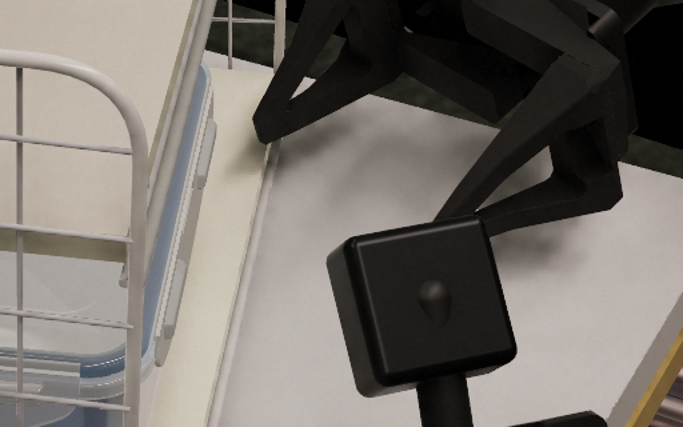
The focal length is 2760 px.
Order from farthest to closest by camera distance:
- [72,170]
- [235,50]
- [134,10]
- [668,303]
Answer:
1. [235,50]
2. [668,303]
3. [134,10]
4. [72,170]

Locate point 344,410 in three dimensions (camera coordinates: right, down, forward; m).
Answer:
(0.001, 0.068, 0.953)

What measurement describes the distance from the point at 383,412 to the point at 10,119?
10.37 inches

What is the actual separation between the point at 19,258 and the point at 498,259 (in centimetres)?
37.1

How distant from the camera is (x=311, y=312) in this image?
99.9 centimetres

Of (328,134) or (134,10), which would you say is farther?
(328,134)

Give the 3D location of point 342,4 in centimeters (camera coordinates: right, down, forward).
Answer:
(0.0, -7.8, 103.6)

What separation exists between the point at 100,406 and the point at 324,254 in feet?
1.070

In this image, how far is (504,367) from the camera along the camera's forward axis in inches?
38.52

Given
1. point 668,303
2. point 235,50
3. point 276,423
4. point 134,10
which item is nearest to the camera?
point 134,10

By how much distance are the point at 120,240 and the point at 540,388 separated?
31.7 centimetres

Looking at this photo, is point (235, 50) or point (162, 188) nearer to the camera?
point (162, 188)

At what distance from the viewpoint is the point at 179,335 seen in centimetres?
96.1

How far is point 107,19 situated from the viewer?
77.6 centimetres

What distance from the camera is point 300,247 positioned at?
1033 millimetres

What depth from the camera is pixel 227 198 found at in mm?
1034

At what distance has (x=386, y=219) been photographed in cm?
105.2

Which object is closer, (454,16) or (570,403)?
(570,403)

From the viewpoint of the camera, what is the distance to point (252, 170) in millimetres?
1051

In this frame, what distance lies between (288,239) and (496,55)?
10.7 cm

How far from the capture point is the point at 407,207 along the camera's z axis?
41.71 inches

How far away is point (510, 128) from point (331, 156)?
12.6 cm

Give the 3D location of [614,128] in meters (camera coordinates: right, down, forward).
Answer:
(0.098, -0.030, 0.991)
